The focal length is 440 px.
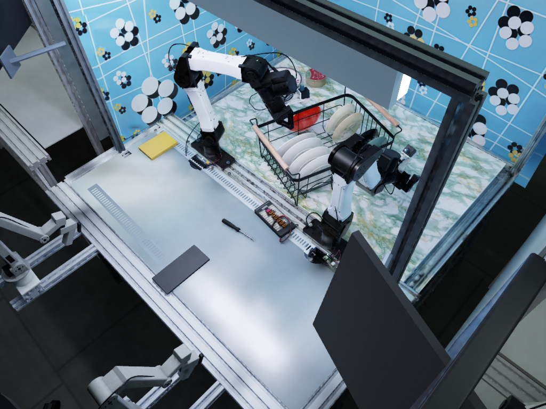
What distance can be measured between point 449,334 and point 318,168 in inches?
44.94

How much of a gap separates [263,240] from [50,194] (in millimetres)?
836

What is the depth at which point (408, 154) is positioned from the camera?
1455 mm

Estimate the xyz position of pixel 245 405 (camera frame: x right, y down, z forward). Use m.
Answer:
(-0.076, 0.543, 1.178)

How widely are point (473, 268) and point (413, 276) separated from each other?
996 mm

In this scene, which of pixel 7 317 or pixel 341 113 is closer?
pixel 341 113

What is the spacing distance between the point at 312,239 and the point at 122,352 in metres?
1.152

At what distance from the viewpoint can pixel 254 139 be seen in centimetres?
179.3

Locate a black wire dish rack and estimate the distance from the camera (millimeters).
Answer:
(382, 110), 1584 millimeters

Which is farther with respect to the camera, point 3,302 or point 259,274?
point 3,302

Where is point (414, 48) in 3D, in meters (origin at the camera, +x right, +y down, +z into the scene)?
(0.170, -0.187, 0.523)

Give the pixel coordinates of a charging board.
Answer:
(283, 224)

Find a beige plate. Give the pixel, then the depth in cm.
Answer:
[345, 132], 168.6 cm

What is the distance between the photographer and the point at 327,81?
2.014 m

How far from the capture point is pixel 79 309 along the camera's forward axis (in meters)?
2.168

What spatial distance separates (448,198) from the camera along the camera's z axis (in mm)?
1584

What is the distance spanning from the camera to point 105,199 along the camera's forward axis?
1.613 meters

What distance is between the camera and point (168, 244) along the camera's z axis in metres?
1.488

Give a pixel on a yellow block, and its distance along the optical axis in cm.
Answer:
[157,150], 174.1 cm

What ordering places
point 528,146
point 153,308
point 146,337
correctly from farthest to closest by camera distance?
1. point 146,337
2. point 528,146
3. point 153,308

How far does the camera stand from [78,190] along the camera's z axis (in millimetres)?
1642
